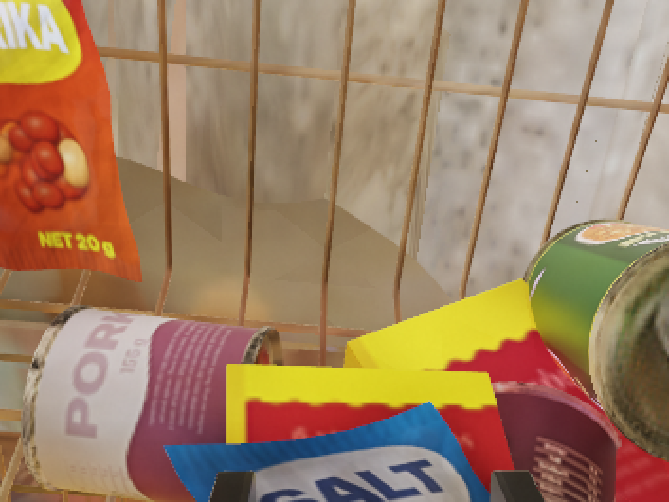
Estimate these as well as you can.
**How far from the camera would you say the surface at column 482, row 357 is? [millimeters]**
about 244 mm

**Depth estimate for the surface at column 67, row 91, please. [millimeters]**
about 245 mm

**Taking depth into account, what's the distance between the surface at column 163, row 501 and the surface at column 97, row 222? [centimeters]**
about 8.0 cm

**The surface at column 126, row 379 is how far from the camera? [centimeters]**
about 21.4 cm

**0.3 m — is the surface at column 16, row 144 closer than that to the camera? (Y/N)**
Y

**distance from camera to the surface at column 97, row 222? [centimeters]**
about 24.0 cm

